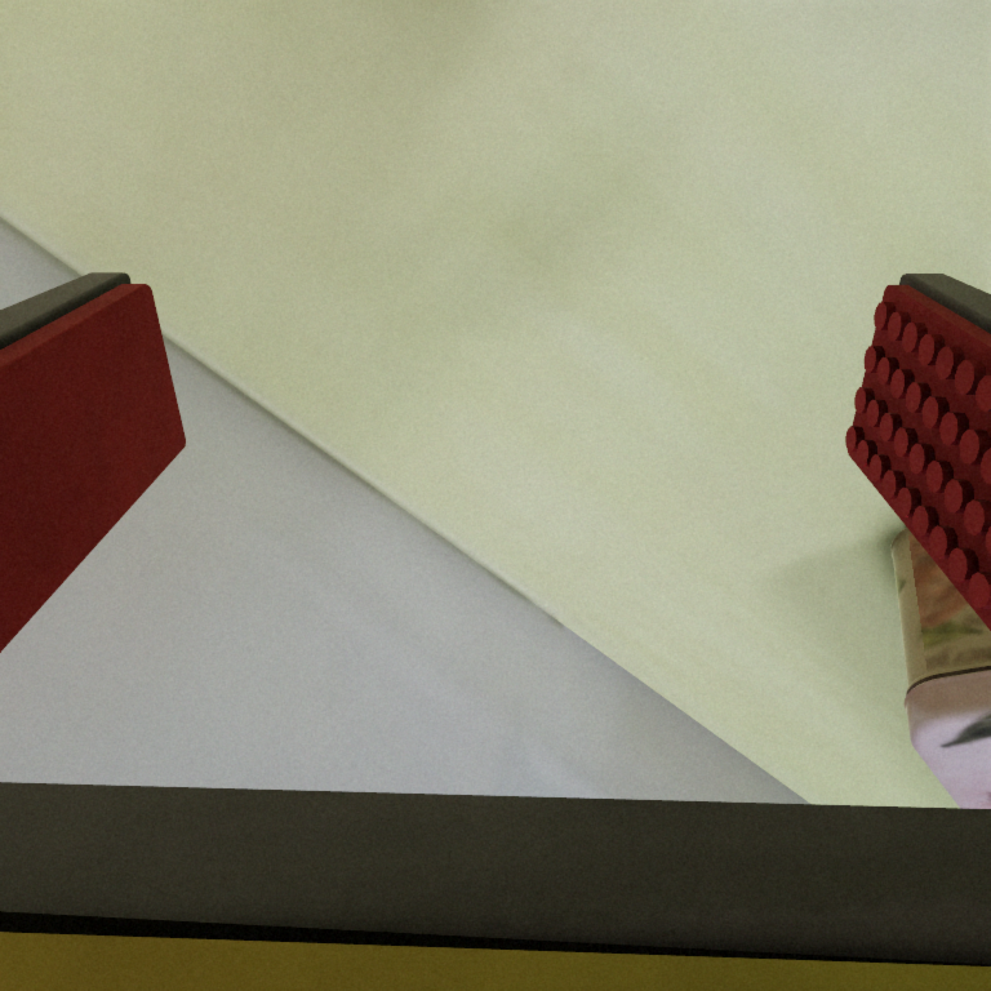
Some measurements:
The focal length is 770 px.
Is the spot at (208, 74) still farther away than 300mm along the line the tool tip is pointing? Reply YES or NO.
NO
How far the fingers are from the spot at (848, 132), in millimetres? Reply in plain English.
The spot at (848, 132) sits 145mm from the gripper's fingertips.
Please state the horizontal and vertical adjustment that aligns the gripper's axis with the spot at (208, 74). In millimetres, please. Reply in plain English.
Before approaching the spot at (208, 74), the arm must first move 94mm to the left and 30mm up.
how far the spot at (770, 630) from gripper fingers
In millimetres, please. Reply in plain English.
The spot at (770, 630) lies roughly 276mm from the fingertips.
